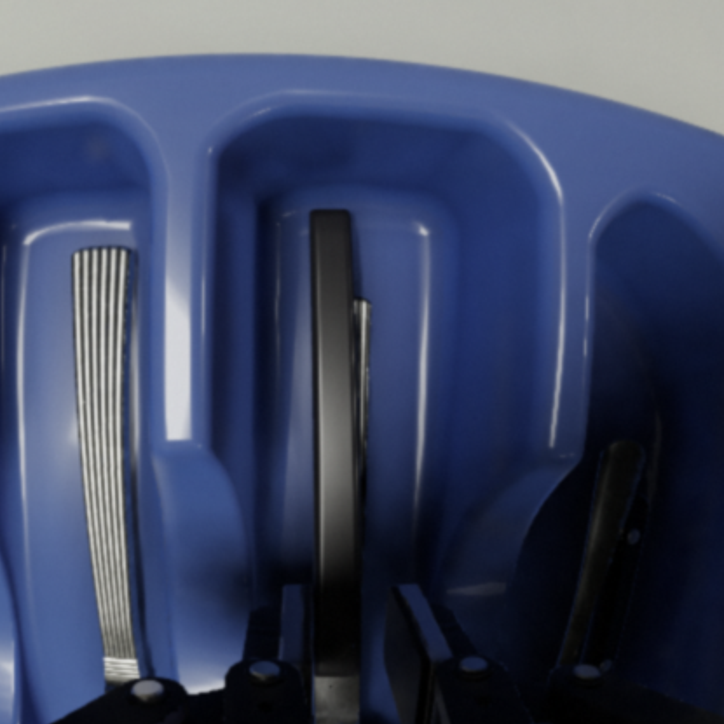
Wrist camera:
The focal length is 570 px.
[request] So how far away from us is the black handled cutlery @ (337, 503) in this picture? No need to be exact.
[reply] Approx. 0.12 meters.
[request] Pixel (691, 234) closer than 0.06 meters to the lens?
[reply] No.
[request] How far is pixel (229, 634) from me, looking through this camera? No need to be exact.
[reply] Approx. 0.13 meters.
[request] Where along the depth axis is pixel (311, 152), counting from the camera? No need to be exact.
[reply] Approx. 0.11 meters.
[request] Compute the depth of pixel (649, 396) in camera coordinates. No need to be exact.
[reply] Approx. 0.15 meters.
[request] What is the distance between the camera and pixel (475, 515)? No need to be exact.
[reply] Approx. 0.12 meters.
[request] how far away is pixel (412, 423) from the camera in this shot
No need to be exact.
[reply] Approx. 0.14 meters.
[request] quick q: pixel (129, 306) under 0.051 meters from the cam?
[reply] No.
